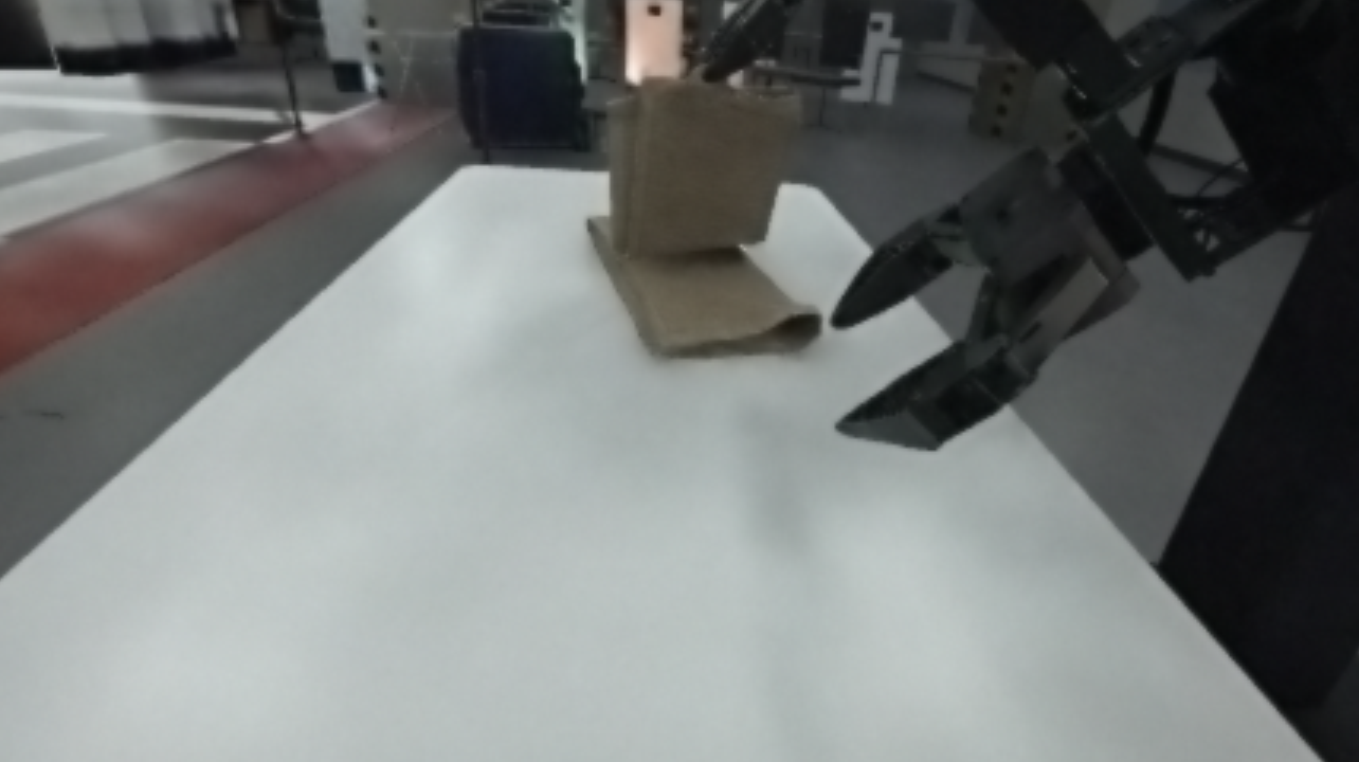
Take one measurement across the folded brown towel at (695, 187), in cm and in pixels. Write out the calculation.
Physical span ≈ 23.8 cm
Endpoints: (685, 79), (713, 361)
Span in the image = √((713 − 685)² + (361 − 79)²) = 283 px
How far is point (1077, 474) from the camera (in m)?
1.930
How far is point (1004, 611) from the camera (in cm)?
37.6
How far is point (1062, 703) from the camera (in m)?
0.327
